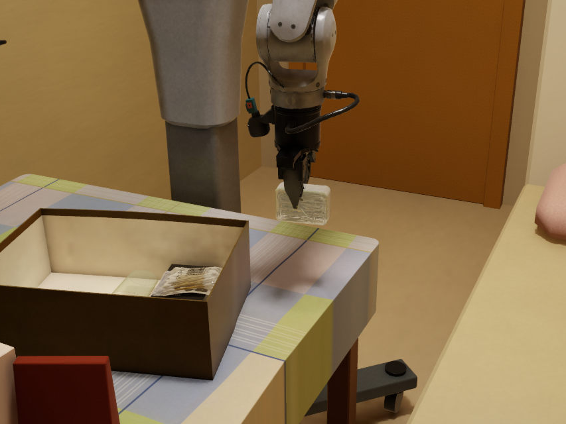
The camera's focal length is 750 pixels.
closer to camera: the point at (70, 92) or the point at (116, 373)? The point at (116, 373)
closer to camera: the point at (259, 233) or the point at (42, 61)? The point at (259, 233)
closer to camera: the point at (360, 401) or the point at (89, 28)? The point at (360, 401)
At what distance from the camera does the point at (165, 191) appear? 9.8 ft
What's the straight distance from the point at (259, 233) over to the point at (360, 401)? 2.4 ft
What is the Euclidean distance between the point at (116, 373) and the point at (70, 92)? 5.2 ft
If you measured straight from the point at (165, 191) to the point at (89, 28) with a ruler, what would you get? 2.5 ft
